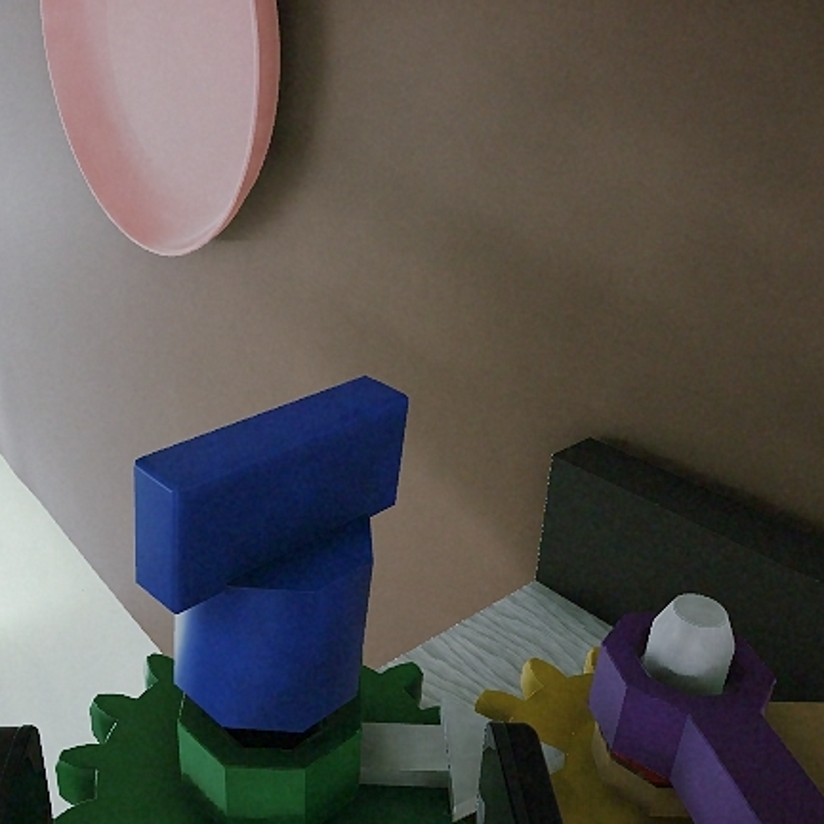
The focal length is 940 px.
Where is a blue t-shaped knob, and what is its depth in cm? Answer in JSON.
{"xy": [227, 517], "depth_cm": 14.3}
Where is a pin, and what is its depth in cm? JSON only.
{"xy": [695, 628], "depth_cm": 16.3}
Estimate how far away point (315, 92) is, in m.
0.38
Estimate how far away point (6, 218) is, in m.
0.70
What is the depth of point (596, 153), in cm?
28.7
